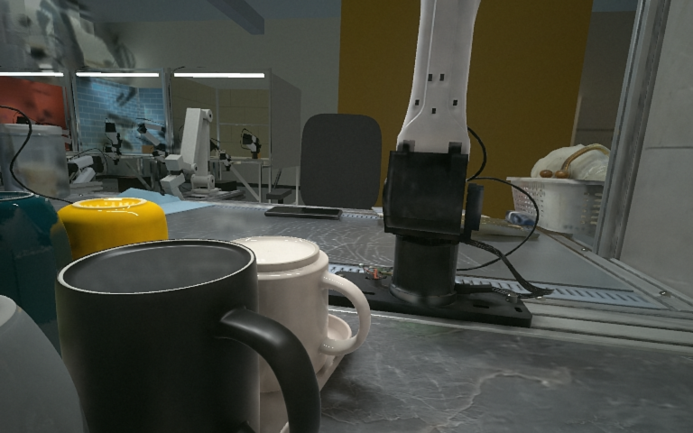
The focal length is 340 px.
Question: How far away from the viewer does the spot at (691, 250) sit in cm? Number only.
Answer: 41.6

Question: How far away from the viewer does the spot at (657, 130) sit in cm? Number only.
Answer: 48.4

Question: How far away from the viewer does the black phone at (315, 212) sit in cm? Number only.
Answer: 76.4

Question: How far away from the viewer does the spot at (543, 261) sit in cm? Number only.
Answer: 51.4

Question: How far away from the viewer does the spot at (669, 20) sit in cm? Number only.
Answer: 47.3

